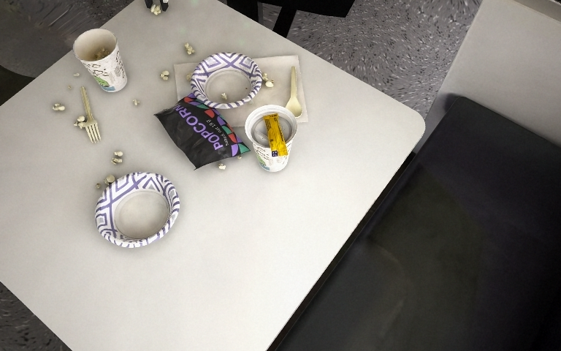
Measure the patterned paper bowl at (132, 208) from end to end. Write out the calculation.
Actual size ~ 15.2 cm
Edge pixels: (98, 229), (175, 190)
Apparent size = sqrt((175 - 98)**2 + (229 - 190)**2) = 86 px
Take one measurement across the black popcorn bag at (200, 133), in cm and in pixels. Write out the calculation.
Actual size ~ 11.1 cm
Edge pixels: (179, 149), (223, 117)
Apparent size = sqrt((223 - 179)**2 + (149 - 117)**2) = 54 px
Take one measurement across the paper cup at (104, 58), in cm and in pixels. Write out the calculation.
Actual size ~ 8.0 cm
Edge pixels: (89, 71), (118, 47)
Apparent size = sqrt((118 - 89)**2 + (71 - 47)**2) = 38 px
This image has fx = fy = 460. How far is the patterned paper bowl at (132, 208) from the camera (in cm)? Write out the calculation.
Depth = focal length * actual size / apparent size = 460 * 15.2 / 86 = 81.3 cm
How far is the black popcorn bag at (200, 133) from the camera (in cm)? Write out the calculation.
Depth = focal length * actual size / apparent size = 460 * 11.1 / 54 = 94.6 cm
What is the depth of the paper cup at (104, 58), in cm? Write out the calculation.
Depth = focal length * actual size / apparent size = 460 * 8.0 / 38 = 96.8 cm
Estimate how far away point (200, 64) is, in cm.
99.1
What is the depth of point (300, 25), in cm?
210.5
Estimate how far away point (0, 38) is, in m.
2.073
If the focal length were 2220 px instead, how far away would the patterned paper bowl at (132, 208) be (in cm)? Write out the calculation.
Depth = focal length * actual size / apparent size = 2220 * 15.2 / 86 = 392.4 cm
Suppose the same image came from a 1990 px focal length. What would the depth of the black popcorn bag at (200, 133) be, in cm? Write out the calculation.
Depth = focal length * actual size / apparent size = 1990 * 11.1 / 54 = 409.1 cm
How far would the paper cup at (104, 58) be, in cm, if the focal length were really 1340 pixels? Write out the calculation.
Depth = focal length * actual size / apparent size = 1340 * 8.0 / 38 = 282.1 cm
